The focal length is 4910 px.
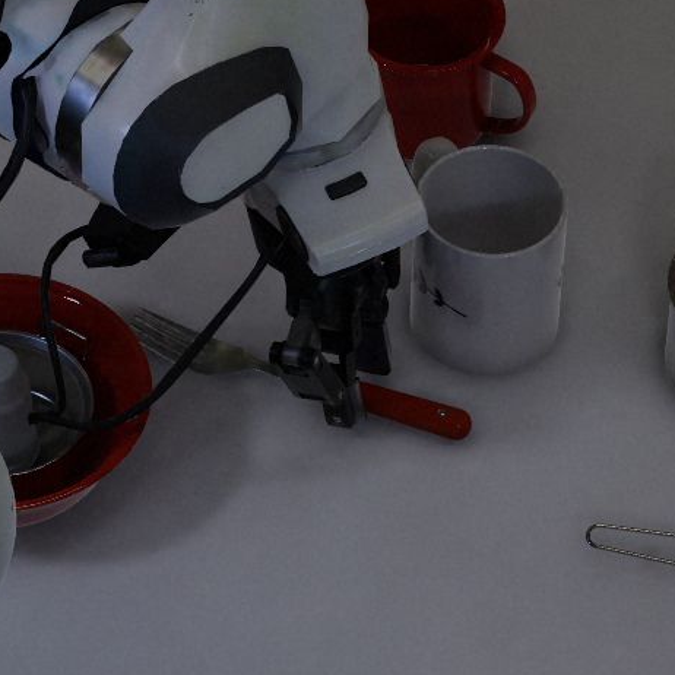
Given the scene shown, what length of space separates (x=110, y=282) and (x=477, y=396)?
215mm

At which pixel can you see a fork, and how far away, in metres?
(390, 408), 2.633 metres

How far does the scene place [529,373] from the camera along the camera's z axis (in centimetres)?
266.7

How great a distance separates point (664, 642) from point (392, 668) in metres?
0.142

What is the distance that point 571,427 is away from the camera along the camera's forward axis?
2.643m

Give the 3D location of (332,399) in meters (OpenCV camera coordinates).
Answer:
(-0.003, 0.032, 2.572)

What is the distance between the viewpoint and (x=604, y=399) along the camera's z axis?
265.6 centimetres

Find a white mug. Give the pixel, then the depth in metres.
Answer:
(512, 314), 2.629 metres

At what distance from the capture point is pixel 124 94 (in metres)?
2.366

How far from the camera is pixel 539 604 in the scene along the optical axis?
256.4 cm

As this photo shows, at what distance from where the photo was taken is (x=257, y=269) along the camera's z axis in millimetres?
2496

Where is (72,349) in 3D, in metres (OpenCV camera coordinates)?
(-0.142, 0.007, 2.632)

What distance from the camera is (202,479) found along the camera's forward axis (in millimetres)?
2614

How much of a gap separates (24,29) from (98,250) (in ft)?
0.484

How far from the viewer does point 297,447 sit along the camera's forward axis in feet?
8.627
